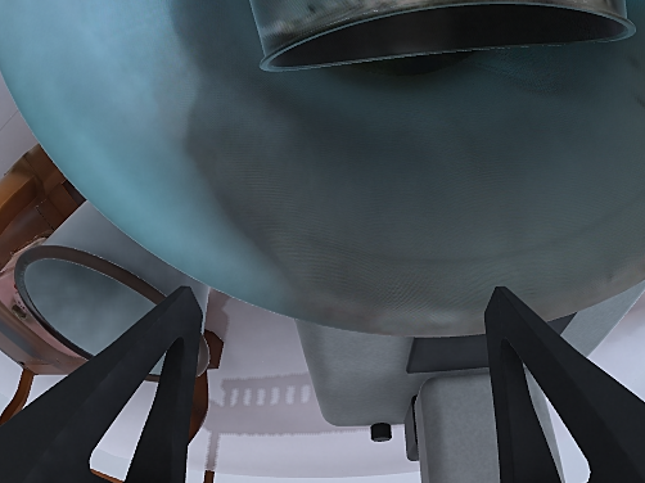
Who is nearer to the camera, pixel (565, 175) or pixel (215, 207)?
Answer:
pixel (215, 207)
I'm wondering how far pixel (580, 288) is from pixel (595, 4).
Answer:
approx. 5.5 in
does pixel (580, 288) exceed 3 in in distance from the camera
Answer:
yep
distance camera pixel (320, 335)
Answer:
approx. 14.7 in
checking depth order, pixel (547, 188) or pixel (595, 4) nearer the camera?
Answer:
pixel (595, 4)
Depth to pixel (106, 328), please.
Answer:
approx. 13.1 in
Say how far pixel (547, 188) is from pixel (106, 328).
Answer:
approx. 17.1 in
